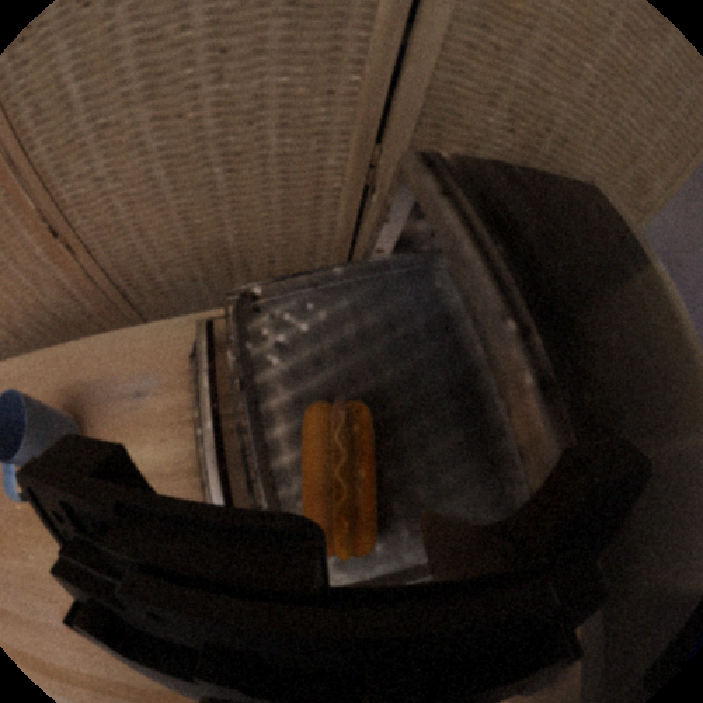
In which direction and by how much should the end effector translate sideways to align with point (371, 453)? 1.4 centimeters to the right
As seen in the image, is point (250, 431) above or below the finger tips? above
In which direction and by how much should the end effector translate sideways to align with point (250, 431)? 6.9 centimeters to the left
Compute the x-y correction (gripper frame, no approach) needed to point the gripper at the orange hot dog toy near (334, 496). 0.8 centimeters to the left / 1.3 centimeters down
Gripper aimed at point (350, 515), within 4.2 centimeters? yep
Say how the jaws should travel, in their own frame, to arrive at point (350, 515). 0.1 centimeters to the right / 2.3 centimeters down / 2.2 centimeters forward
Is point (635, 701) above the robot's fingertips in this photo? nope
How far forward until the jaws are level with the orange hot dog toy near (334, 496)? around 3.0 centimeters
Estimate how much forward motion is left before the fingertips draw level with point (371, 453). around 5.2 centimeters
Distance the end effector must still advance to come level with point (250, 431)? around 7.2 centimeters
